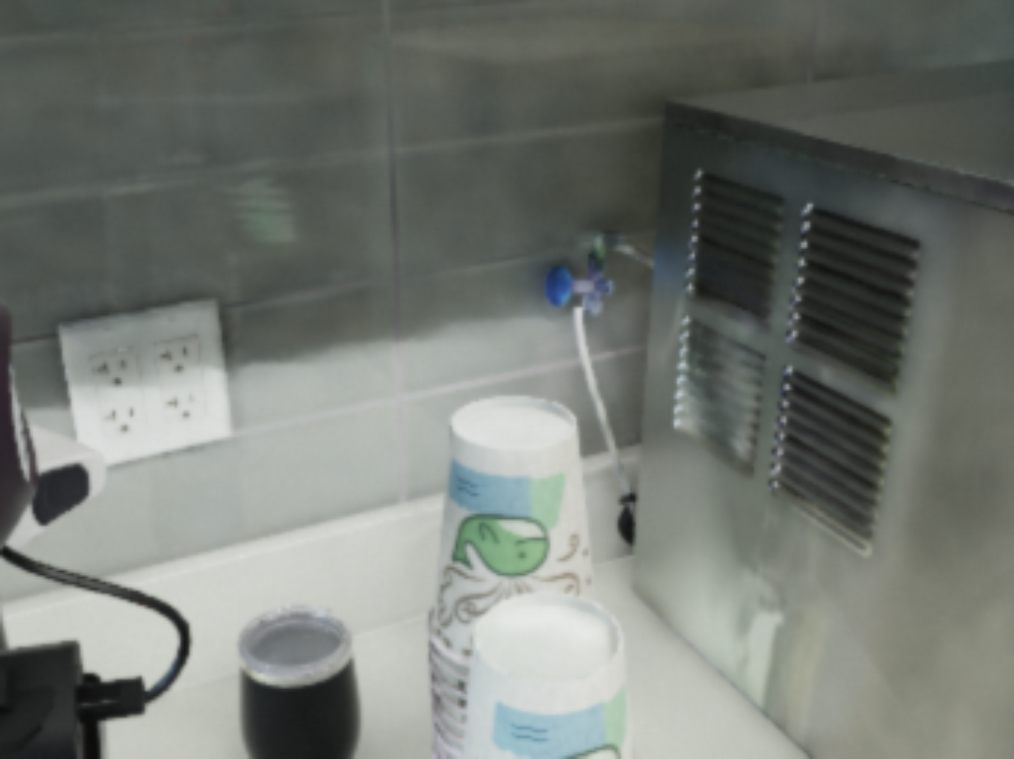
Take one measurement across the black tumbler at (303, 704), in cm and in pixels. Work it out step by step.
Actual size ≈ 8.3 cm
Edges: (239, 704), (360, 704)
Size in the image = 360 − 239 = 121 px
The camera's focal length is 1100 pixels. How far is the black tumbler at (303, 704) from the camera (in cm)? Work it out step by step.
Depth = focal length × actual size / size in the image = 1100 × 8.3 / 121 = 75.5 cm
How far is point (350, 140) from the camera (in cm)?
82.1
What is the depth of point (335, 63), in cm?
79.7
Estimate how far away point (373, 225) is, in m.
0.851
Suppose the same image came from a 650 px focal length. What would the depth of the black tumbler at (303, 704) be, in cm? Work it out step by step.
Depth = focal length × actual size / size in the image = 650 × 8.3 / 121 = 44.6 cm
